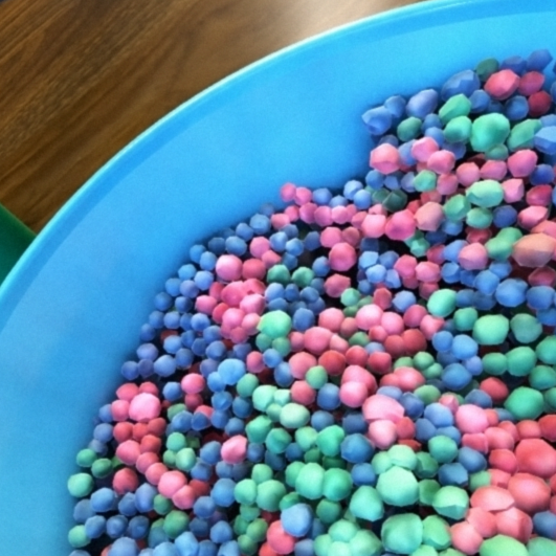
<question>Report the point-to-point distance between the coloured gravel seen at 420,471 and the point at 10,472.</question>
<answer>Roughly 77 millimeters.</answer>
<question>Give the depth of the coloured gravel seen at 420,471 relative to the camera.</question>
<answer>Roughly 82 millimeters.</answer>
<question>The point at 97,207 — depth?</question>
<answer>Roughly 104 millimeters.</answer>
